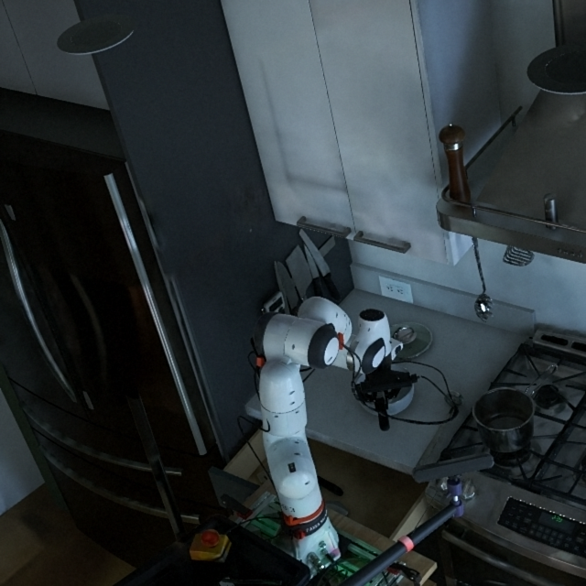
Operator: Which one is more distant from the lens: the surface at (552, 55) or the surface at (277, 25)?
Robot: The surface at (277, 25).
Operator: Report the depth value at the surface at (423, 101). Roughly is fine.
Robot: 3.0 m.
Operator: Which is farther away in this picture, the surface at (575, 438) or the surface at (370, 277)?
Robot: The surface at (370, 277).
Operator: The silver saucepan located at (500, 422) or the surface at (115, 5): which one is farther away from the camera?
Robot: The silver saucepan located at (500, 422).
